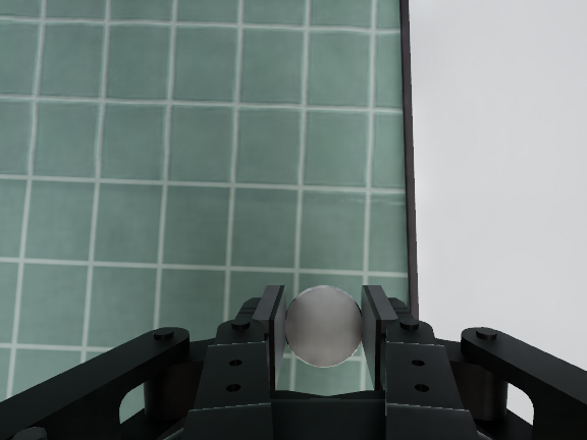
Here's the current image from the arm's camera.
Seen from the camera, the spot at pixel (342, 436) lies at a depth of 0.07 m.
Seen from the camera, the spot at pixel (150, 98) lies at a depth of 0.25 m.
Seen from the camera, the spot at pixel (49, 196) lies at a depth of 0.24 m.
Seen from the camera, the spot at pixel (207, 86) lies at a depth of 0.24 m.
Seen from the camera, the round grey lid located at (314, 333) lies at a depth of 0.15 m.
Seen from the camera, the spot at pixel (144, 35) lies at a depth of 0.25 m.
